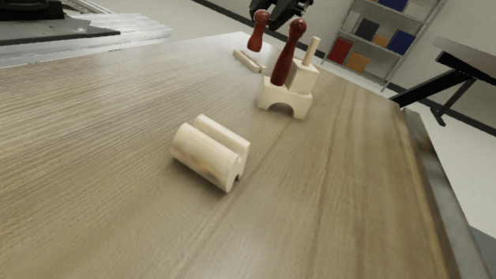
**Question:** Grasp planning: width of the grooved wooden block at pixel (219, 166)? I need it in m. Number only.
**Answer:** 0.04

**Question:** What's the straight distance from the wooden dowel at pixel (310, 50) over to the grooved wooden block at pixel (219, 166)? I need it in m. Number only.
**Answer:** 0.19

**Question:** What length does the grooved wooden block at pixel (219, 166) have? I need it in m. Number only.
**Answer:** 0.06

